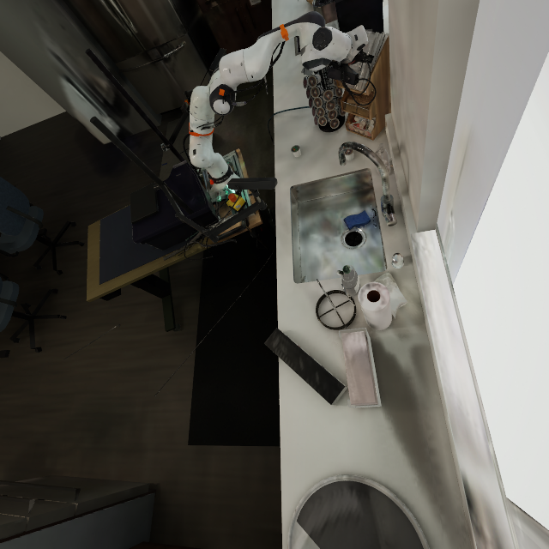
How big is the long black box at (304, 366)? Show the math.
Physical size ≈ 36.3 cm
Edges: (269, 336), (340, 397)
Size in pixels = √((340 - 269)² + (397 - 336)²) = 94 px
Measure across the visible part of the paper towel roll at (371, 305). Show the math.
Physical size ≈ 9.2 cm
Edges: (361, 307), (390, 304)
Size in pixels = √((390 - 361)² + (307 - 304)²) = 29 px
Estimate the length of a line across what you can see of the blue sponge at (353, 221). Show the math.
Physical size ≈ 11.6 cm
Edges: (345, 224), (367, 216)
Size in pixels = √((367 - 345)² + (224 - 216)²) = 23 px
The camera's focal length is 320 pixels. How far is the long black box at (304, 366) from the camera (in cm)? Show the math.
Distance from the camera = focal length · physical size / size in pixels = 320 · 36.3 / 94 = 123.6 cm
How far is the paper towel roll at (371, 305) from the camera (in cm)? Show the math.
Distance from the camera = focal length · physical size / size in pixels = 320 · 9.2 / 29 = 101.5 cm
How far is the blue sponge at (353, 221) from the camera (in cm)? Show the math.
Distance from the camera = focal length · physical size / size in pixels = 320 · 11.6 / 23 = 161.4 cm
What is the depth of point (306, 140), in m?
1.783
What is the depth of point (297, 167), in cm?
173.3
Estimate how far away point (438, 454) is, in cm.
106.9
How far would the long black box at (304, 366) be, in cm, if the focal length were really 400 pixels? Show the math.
Distance from the camera = focal length · physical size / size in pixels = 400 · 36.3 / 94 = 154.5 cm
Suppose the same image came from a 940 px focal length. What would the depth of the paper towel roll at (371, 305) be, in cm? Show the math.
Distance from the camera = focal length · physical size / size in pixels = 940 · 9.2 / 29 = 298.2 cm
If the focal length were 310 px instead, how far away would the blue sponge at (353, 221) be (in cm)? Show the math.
Distance from the camera = focal length · physical size / size in pixels = 310 · 11.6 / 23 = 156.3 cm
